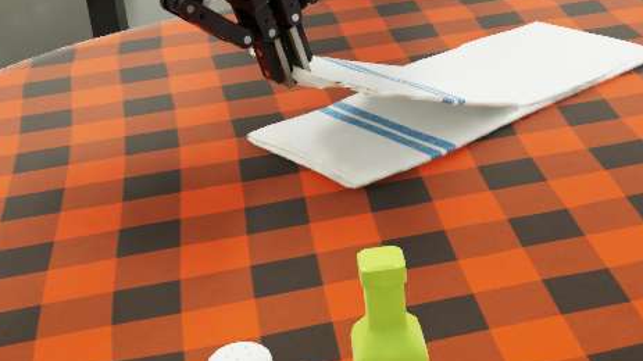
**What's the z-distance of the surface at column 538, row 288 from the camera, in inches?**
26.2 inches

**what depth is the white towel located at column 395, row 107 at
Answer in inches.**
36.3 inches

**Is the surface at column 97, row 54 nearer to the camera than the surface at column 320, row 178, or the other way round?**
the surface at column 320, row 178

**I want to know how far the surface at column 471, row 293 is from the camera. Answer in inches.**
26.3 inches

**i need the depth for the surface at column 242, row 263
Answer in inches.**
28.7 inches

